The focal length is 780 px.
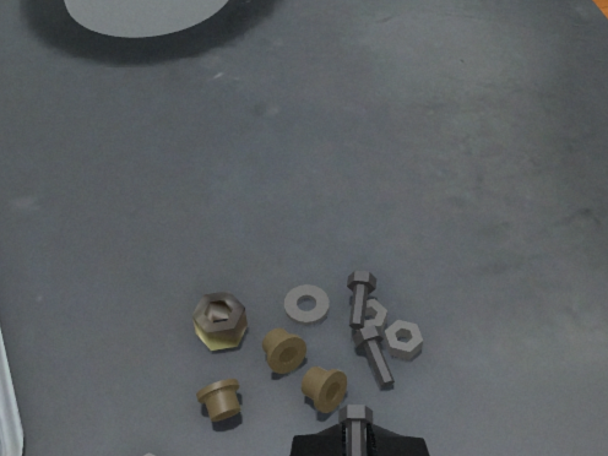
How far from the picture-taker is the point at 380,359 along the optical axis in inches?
10.12

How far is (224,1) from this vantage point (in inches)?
15.87

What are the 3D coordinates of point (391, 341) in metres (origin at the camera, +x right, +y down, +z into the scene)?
(0.029, 0.037, 0.262)

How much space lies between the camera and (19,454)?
0.243 meters

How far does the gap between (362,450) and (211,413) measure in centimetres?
4.9

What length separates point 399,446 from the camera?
190 mm

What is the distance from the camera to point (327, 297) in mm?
278

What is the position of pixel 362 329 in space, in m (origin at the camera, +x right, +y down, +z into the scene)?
(0.019, 0.033, 0.261)

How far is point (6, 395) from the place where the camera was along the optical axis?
0.256 metres

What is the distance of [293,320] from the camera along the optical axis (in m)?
0.273

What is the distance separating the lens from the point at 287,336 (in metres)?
0.254
